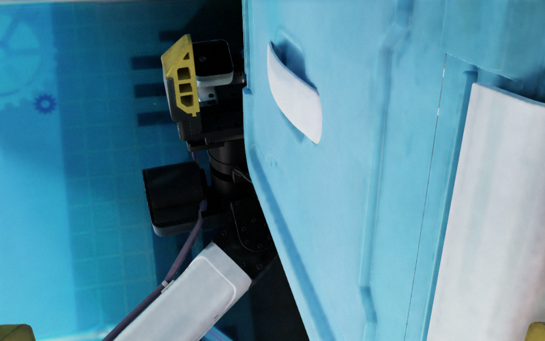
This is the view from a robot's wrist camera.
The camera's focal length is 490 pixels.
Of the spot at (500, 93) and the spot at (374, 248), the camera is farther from the spot at (374, 248).
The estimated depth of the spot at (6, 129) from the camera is 27 inches.
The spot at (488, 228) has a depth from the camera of 4 inches.
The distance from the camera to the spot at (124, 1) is 29 inches.
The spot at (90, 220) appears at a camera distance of 27 inches.
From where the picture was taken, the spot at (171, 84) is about 16 inches away.
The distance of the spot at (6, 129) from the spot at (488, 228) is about 28 inches.
